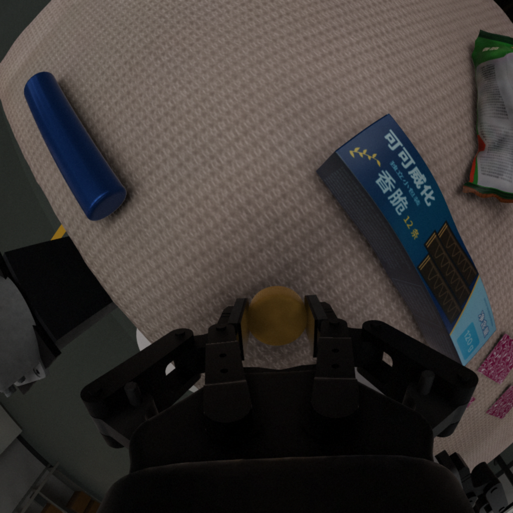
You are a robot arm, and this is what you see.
> What's the distance from the claw tips to the playing card @ [502, 357]? No need to be exact. Use a full sentence.
Right now, the playing card @ [502, 357] is 32 cm from the gripper tips.
